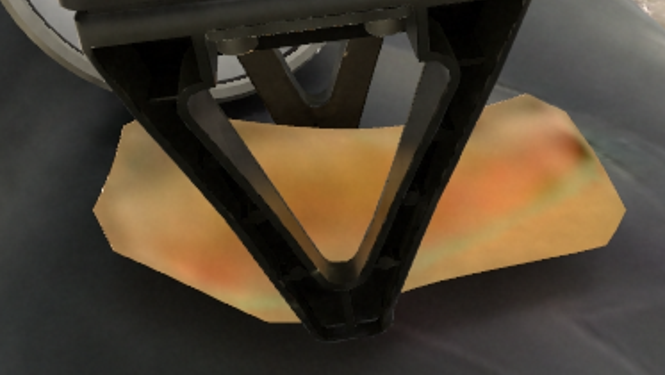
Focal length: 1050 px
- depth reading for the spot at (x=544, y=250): 7.8 inches
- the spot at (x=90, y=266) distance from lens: 9.0 inches
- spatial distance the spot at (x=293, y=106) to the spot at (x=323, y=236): 2.1 inches
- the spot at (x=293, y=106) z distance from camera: 9.6 inches
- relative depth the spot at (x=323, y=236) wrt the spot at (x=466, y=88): 1.4 inches
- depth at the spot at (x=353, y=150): 8.5 inches
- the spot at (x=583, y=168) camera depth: 8.2 inches
